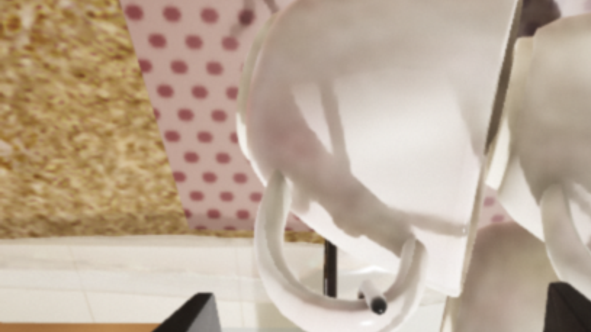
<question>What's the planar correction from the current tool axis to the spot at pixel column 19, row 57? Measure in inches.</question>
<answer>The in-plane displacement from the gripper axis to the spot at pixel column 19, row 57 amounts to 5.7 in left and 0.5 in down.</answer>
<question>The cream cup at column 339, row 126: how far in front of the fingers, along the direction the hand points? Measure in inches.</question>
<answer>The cream cup at column 339, row 126 is 1.1 in ahead.</answer>
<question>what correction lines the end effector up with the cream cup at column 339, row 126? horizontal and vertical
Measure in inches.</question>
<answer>The offset is 0.3 in left and 0.8 in up.</answer>
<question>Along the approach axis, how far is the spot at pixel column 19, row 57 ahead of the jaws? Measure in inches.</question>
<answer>Around 6.0 in forward.</answer>
